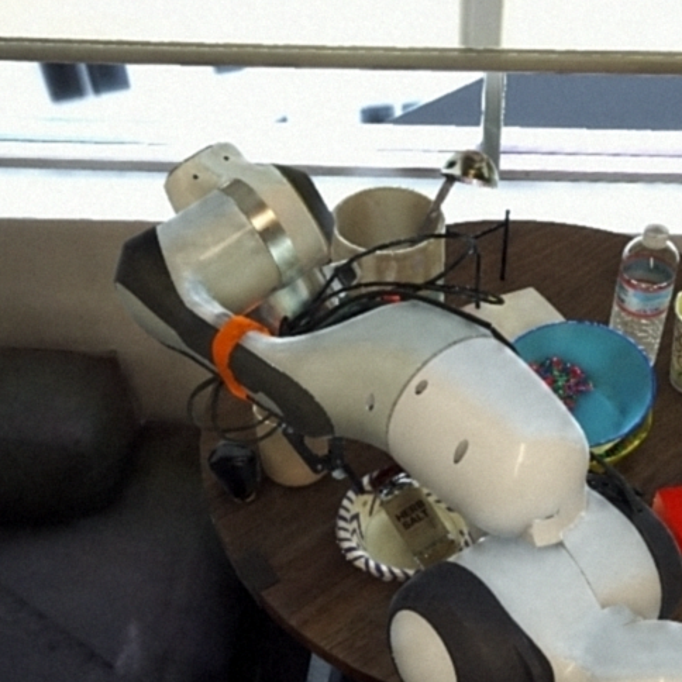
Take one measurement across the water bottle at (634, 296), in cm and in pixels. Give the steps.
Real size ≈ 6.2 cm
Edges: (615, 293), (669, 304)
Size in the image = √((669 − 615)² + (304 − 293)²) = 55 px
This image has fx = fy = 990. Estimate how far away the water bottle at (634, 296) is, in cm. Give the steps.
Distance from the camera = focal length × real size ÷ size in the image = 990 × 6.2 ÷ 55 = 111.6 cm
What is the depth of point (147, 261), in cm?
75.8
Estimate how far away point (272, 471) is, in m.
1.074
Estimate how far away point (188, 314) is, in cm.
74.0
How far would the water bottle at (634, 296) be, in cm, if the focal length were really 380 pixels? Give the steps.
Distance from the camera = focal length × real size ÷ size in the image = 380 × 6.2 ÷ 55 = 42.8 cm
